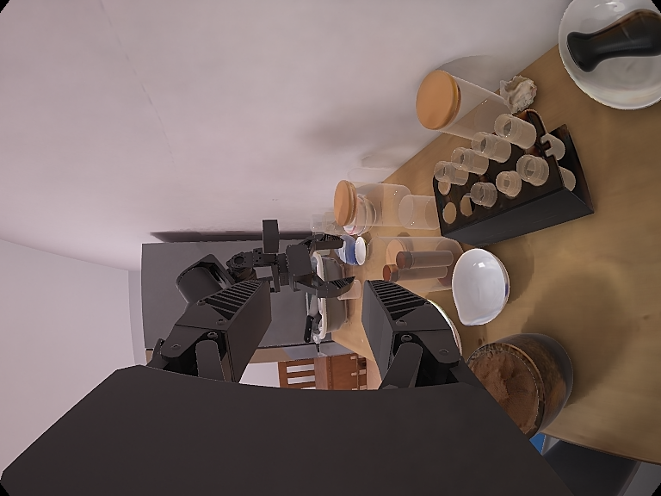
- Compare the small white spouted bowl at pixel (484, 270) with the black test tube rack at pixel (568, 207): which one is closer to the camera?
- the black test tube rack
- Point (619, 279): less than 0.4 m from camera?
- yes
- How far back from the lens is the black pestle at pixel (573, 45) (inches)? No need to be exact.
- approximately 6 in
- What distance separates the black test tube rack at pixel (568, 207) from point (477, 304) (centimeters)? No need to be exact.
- approximately 23 cm
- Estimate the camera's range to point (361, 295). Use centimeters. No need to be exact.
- approximately 91 cm
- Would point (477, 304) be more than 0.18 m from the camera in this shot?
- yes
